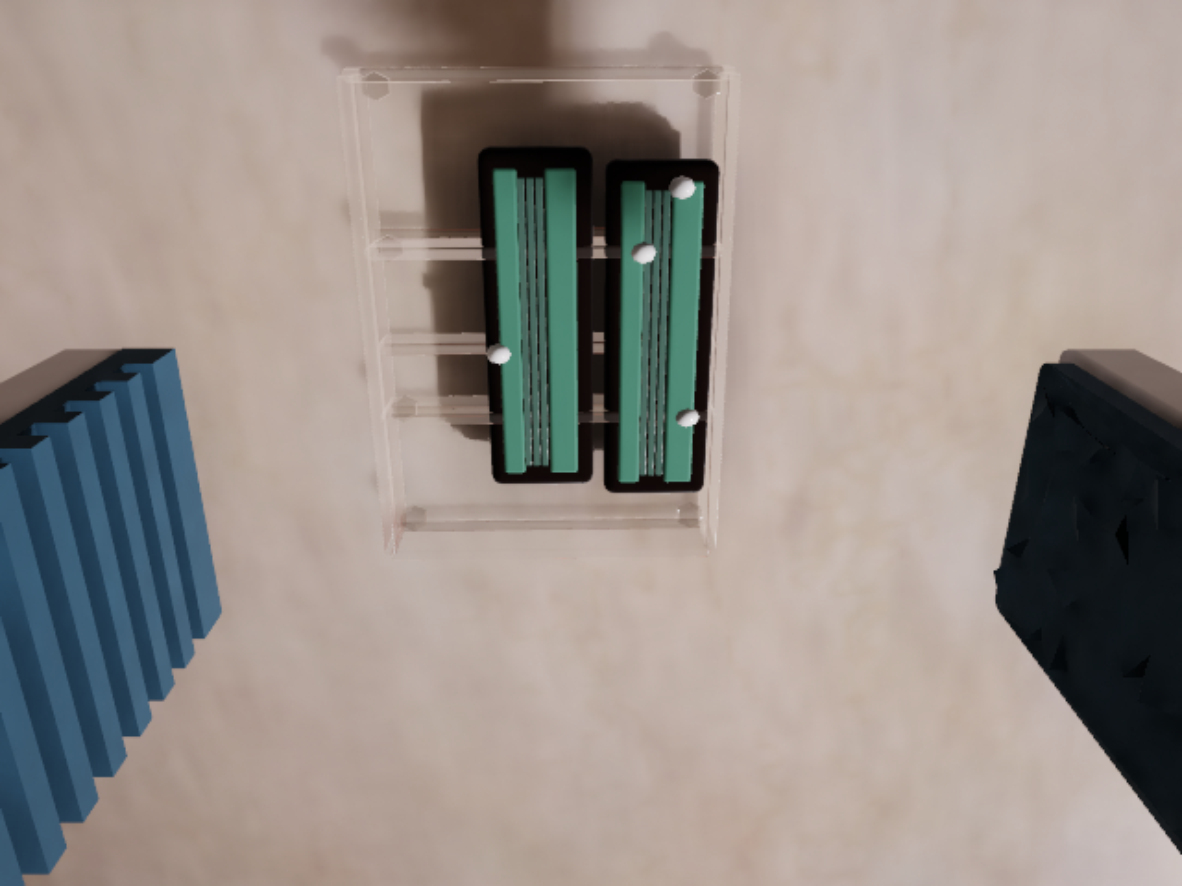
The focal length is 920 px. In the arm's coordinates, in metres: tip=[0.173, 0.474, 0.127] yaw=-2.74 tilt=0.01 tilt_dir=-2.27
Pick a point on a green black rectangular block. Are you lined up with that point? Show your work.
Green black rectangular block: at (647, 355)
Spot straight below the gripper: (593, 350)
Gap right in the picture: about 0.006 m
Gap up in the picture: about 0.001 m
Picture right, in the arm's axes = (cos(yaw), sin(yaw)) = (cos(-2.74), sin(-2.74)) = (-0.920, -0.391)
Picture up, in the arm's axes = (-sin(yaw), cos(yaw)) = (0.391, -0.920)
Move = gap right * picture right + gap up * picture up = 0.006 * (-0.920, -0.391) + 0.001 * (0.391, -0.920) = (-0.005, -0.003) m
Target = tip + move = (0.173, 0.474) + (-0.005, -0.003) = (0.168, 0.471) m
Length of the move = sqrt((-0.005)^2 + (-0.003)^2) = 0.006 m
Lined up (within 0.02 m)? 0.006 < 0.02, so yes
